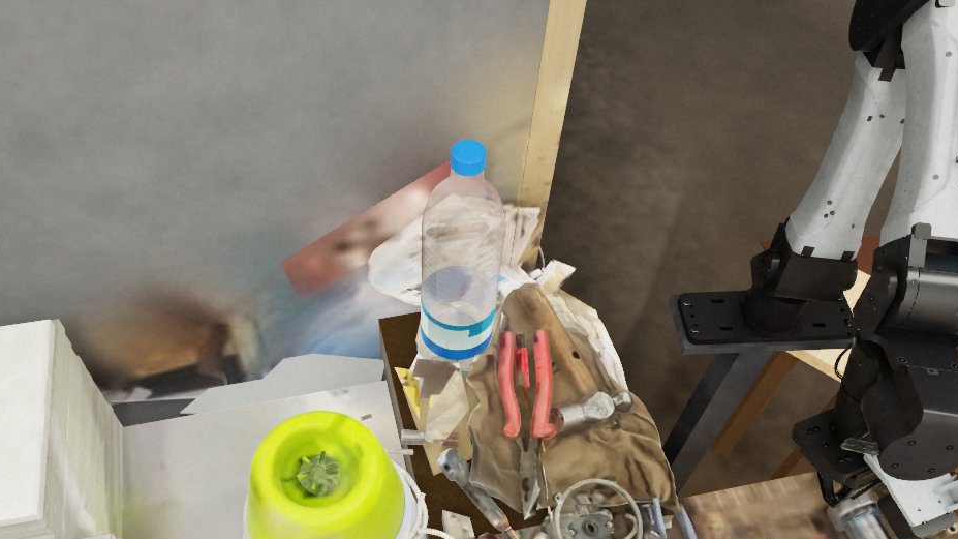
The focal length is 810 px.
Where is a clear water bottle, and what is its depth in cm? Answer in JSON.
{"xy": [475, 208], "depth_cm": 72.5}
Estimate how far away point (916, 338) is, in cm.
61.4
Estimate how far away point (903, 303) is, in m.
0.582
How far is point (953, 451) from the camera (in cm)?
58.0
